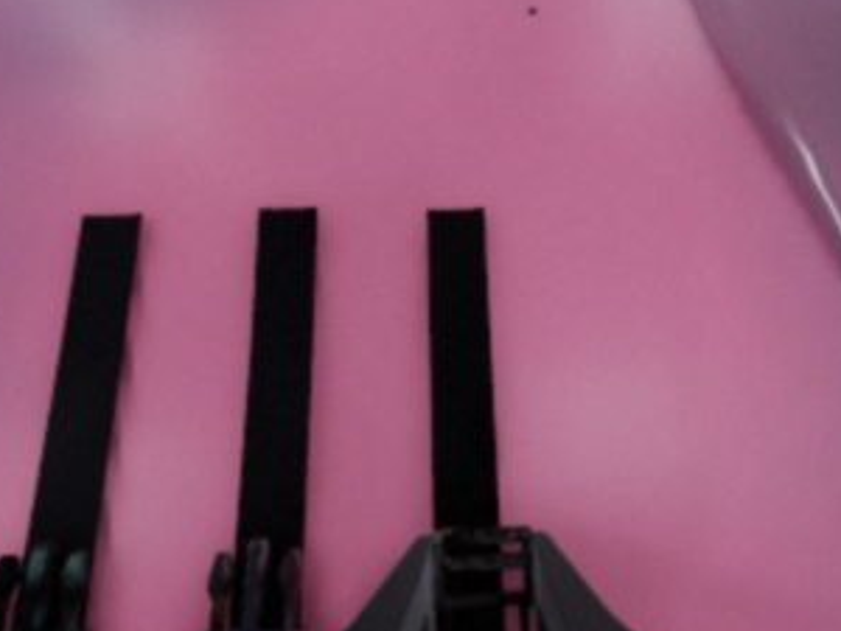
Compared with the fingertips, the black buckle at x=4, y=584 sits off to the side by 110 millimetres left.
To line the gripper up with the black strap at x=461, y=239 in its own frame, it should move 5 millimetres left and 55 millimetres up.
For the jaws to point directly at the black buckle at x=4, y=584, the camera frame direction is down.
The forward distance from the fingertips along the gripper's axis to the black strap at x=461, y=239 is 67 millimetres.
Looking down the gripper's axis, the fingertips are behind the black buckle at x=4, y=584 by 7 millimetres.
